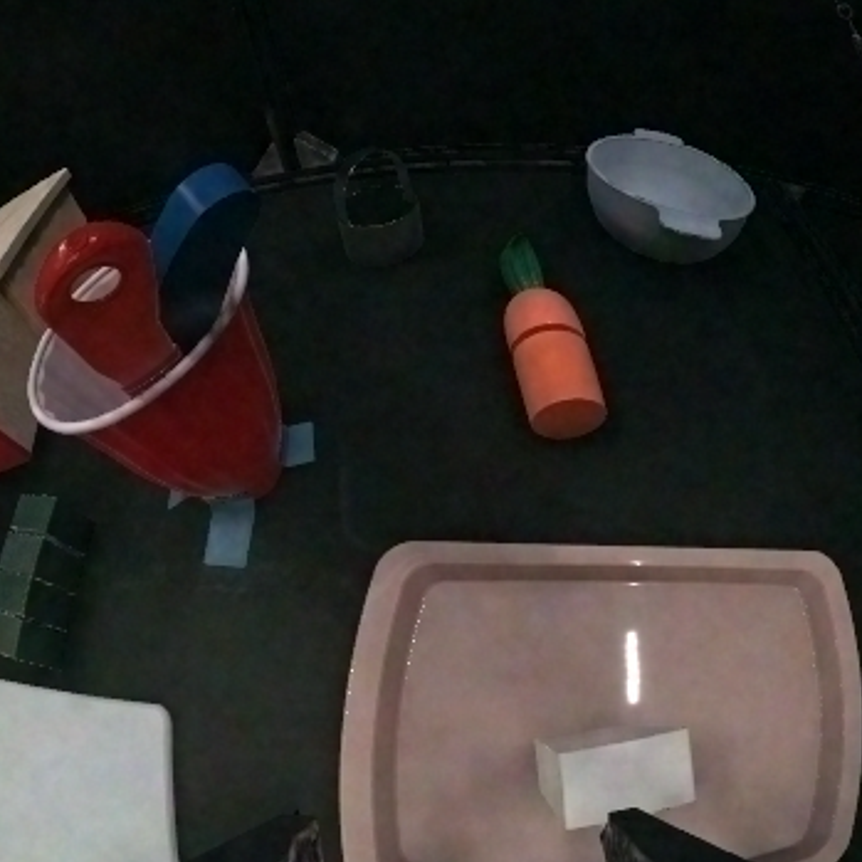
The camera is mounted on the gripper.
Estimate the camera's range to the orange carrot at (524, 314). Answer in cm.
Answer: 22.7 centimetres.
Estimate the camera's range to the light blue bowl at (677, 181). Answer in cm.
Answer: 31.3 centimetres.
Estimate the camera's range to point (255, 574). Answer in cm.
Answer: 21.4 centimetres.
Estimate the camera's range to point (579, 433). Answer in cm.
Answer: 23.2 centimetres.
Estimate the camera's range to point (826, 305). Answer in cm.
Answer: 27.8 centimetres.
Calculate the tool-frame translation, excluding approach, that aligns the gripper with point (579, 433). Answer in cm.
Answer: Right: 5.8 centimetres, then up: 8.2 centimetres.
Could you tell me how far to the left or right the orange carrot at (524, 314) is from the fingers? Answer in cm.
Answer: Right: 3.2 centimetres.
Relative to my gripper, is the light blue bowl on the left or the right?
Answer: Right.
